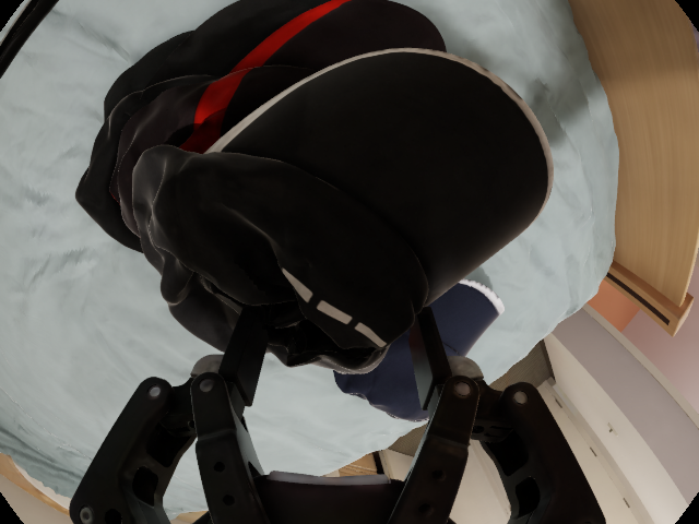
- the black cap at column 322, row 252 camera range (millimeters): 83
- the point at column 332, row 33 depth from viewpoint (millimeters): 141
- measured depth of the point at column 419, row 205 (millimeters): 83
